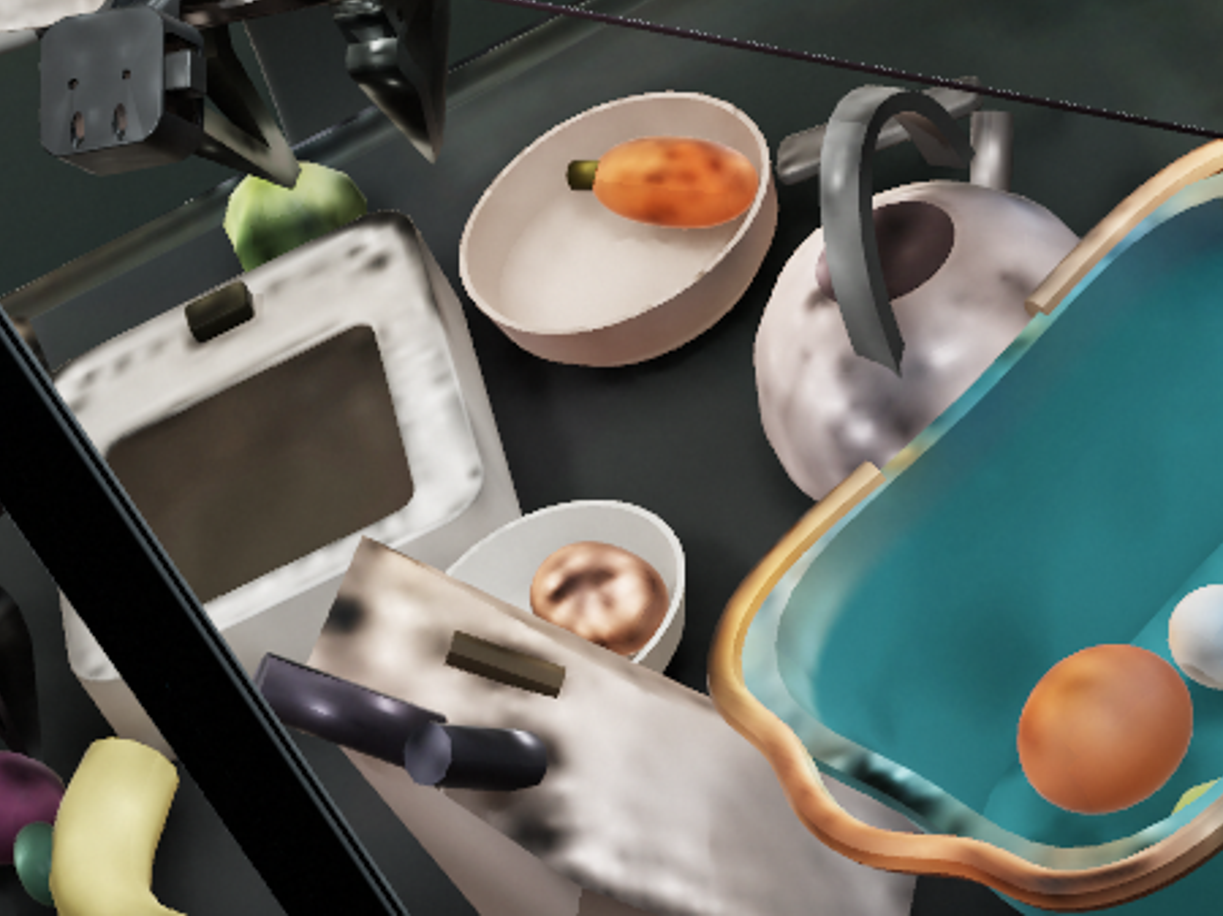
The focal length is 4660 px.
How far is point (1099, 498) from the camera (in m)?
1.432
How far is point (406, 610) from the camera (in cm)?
141.6
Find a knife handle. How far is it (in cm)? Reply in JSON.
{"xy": [457, 754], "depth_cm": 135.2}
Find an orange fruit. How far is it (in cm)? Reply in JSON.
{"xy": [1074, 721], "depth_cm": 137.3}
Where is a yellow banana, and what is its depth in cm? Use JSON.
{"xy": [126, 814], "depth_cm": 154.5}
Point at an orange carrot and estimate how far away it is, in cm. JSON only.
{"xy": [637, 183], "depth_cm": 167.7}
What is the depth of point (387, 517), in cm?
157.2
